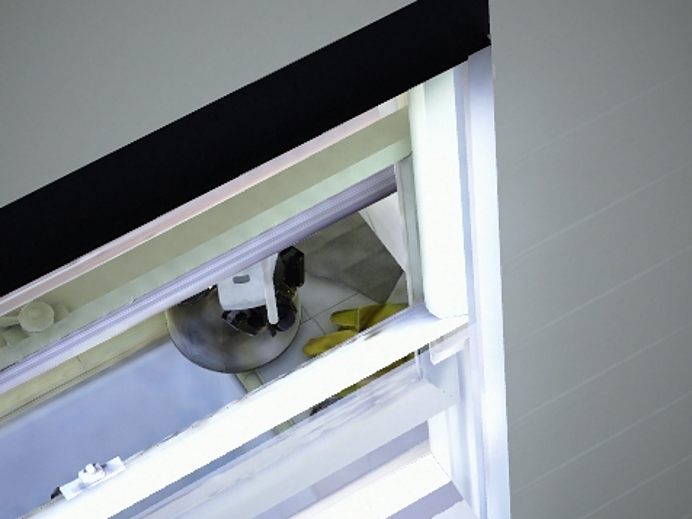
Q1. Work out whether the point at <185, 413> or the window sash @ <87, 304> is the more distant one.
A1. It's the point at <185, 413>.

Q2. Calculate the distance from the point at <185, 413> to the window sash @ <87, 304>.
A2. Best guess: 1.27 meters.

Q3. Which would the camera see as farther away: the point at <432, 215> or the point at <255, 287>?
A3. I think the point at <255, 287>.

